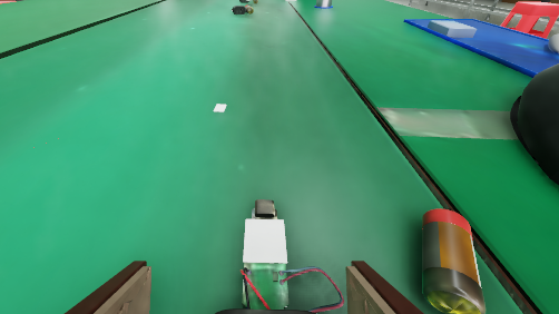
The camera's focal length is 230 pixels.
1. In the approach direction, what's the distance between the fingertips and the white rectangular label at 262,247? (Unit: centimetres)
3.0 centimetres
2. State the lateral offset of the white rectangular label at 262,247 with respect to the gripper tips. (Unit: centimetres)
Right by 0.4 centimetres
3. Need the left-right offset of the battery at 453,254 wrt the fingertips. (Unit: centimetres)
Right by 7.1 centimetres
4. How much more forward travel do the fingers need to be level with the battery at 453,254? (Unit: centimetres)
1.9 centimetres
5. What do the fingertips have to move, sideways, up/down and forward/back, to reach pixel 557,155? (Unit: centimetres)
Right by 16.7 centimetres; up by 4.0 centimetres; forward by 6.1 centimetres
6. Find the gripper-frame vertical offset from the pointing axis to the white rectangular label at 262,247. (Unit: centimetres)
Up by 0.4 centimetres
